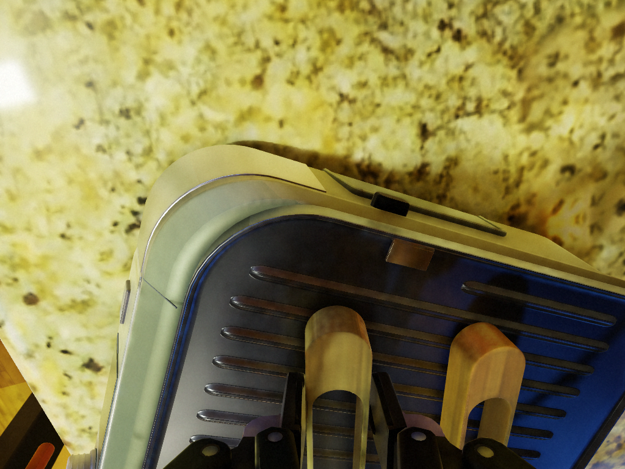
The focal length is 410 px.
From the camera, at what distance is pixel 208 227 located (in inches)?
6.15

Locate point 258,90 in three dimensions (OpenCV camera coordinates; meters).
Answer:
(-0.029, -0.077, 0.218)

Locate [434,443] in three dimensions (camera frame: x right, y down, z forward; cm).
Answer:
(3.6, 6.1, 11.9)

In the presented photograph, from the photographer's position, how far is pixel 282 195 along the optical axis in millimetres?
160

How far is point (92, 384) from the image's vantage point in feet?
0.875

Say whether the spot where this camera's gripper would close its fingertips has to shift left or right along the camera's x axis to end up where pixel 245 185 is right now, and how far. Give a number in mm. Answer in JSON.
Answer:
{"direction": "left", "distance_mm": 36}

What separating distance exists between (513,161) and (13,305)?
0.313 m

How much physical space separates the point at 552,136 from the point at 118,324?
292 millimetres

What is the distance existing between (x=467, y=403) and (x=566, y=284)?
70mm

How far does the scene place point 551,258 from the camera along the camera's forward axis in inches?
8.17

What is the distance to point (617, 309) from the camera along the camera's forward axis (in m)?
0.193

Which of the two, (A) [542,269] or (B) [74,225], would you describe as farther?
(B) [74,225]

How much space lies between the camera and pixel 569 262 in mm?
213

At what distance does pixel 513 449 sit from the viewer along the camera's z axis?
216 millimetres

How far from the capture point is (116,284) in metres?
0.245

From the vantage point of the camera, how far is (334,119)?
0.748ft

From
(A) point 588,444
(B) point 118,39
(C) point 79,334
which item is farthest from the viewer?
(C) point 79,334

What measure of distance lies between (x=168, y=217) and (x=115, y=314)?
0.119 meters

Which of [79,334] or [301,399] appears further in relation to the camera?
[79,334]

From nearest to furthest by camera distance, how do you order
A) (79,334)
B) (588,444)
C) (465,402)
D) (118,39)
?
(465,402)
(118,39)
(588,444)
(79,334)

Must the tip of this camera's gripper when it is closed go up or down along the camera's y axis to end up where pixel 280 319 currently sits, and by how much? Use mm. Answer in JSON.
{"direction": "up", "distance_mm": 31}

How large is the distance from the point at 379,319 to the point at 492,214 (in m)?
0.134

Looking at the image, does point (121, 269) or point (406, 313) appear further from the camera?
point (121, 269)

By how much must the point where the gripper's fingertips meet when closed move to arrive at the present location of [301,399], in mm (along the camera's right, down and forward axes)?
(-14, -7, -22)

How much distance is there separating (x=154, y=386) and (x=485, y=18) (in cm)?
24.8

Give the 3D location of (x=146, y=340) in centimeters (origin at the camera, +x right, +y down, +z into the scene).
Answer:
(-7.1, 4.5, 17.4)

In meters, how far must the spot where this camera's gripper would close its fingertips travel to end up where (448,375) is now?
0.054
